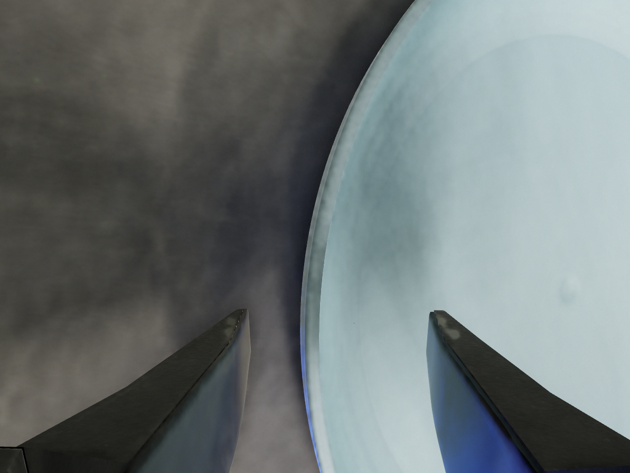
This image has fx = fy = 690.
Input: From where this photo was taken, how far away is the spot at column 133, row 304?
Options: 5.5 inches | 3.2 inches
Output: 5.5 inches
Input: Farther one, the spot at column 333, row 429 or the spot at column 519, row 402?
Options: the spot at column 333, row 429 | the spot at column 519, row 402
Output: the spot at column 333, row 429
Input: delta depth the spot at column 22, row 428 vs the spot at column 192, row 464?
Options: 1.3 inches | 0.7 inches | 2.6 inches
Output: 1.3 inches
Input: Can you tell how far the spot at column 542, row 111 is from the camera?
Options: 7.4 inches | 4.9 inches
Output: 7.4 inches
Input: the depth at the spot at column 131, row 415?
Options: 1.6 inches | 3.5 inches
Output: 3.5 inches
